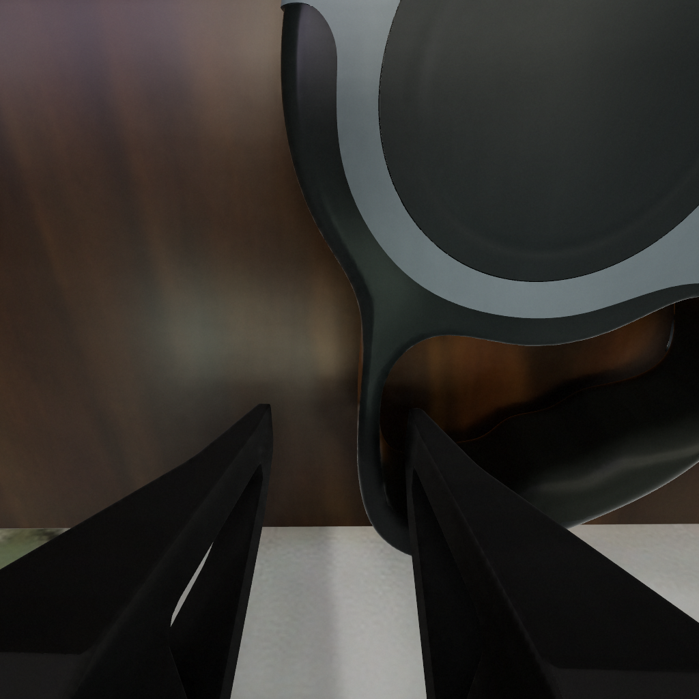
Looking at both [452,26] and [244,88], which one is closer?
[452,26]

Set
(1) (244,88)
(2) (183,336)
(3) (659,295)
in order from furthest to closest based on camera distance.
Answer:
(2) (183,336) > (1) (244,88) > (3) (659,295)

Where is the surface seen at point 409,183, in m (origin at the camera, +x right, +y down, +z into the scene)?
(0.010, -0.026, 0.075)

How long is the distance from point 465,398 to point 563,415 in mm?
27

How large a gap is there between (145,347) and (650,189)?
0.12 meters

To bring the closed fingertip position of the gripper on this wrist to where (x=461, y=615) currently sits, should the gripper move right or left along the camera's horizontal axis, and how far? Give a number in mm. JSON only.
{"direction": "right", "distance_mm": 24}

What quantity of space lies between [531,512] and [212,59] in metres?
0.11

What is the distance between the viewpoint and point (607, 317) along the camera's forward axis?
86 millimetres

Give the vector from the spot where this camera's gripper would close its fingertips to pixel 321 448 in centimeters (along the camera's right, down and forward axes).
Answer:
(-0.7, 1.2, 3.2)

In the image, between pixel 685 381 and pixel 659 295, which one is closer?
pixel 659 295

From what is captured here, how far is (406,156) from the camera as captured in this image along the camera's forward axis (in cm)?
7.3

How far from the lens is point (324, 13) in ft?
0.21

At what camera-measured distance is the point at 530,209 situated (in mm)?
76

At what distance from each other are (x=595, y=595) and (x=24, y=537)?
20.2 centimetres

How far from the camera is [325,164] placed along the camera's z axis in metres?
0.07

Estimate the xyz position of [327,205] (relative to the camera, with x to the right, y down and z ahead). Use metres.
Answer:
(-0.004, -0.024, 0.078)

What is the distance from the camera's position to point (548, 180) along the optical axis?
74 millimetres

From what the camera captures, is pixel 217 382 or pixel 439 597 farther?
pixel 217 382

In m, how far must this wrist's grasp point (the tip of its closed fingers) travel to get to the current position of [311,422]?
0.03

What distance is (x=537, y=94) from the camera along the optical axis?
0.07 meters

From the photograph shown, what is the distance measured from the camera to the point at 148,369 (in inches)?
5.42

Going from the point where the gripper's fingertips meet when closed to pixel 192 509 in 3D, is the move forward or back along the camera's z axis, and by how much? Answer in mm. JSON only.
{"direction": "back", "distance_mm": 53}

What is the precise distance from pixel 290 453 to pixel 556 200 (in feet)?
0.36

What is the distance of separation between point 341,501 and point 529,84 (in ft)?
0.43

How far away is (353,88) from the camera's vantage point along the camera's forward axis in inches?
2.72

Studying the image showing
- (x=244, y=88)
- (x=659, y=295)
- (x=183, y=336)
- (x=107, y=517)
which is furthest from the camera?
(x=183, y=336)

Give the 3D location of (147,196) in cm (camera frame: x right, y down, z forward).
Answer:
(-5.0, -3.8, 11.5)
